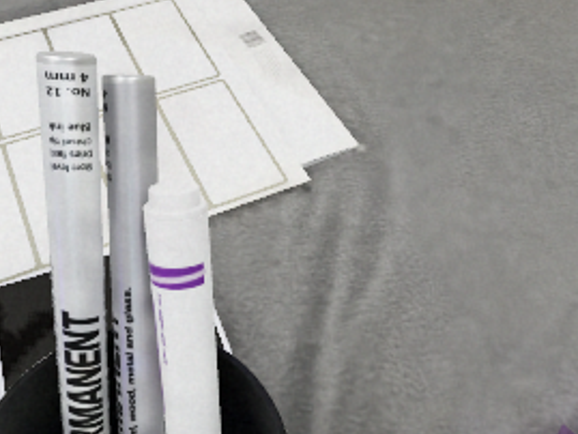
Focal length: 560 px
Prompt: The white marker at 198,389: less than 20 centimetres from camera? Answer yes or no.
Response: Yes.

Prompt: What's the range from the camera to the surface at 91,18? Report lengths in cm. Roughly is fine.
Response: 43 centimetres.

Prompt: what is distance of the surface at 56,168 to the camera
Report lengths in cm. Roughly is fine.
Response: 12 centimetres.

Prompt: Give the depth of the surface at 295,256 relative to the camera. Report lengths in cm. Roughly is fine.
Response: 32 centimetres.

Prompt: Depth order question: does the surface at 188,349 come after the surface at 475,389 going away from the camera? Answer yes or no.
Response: No.

